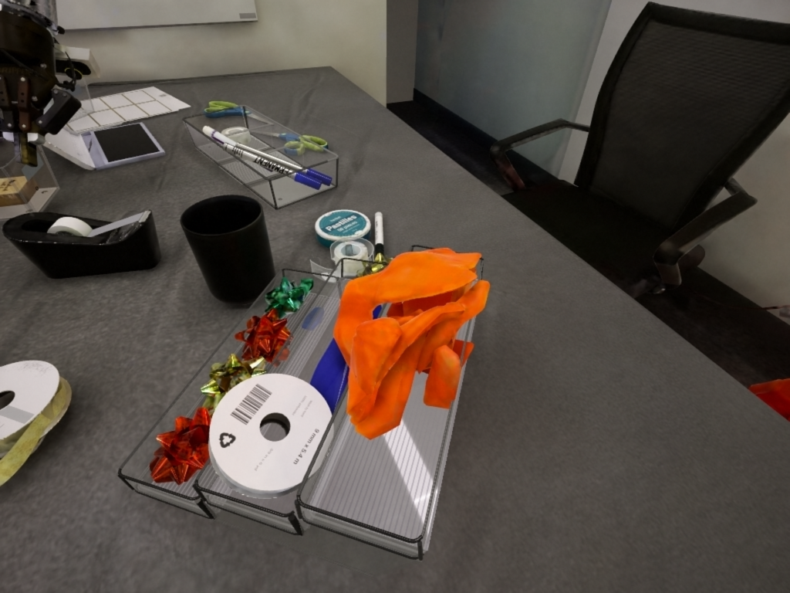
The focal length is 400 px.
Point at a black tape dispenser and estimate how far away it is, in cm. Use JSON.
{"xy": [119, 247], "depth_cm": 48.4}
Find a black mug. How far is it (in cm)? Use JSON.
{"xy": [241, 267], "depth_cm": 42.7}
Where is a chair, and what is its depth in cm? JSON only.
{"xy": [680, 124], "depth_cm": 101.9}
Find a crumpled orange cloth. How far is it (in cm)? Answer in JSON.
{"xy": [389, 342], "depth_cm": 24.8}
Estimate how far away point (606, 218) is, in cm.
114.2
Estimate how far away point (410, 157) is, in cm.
78.6
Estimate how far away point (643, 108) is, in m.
1.079
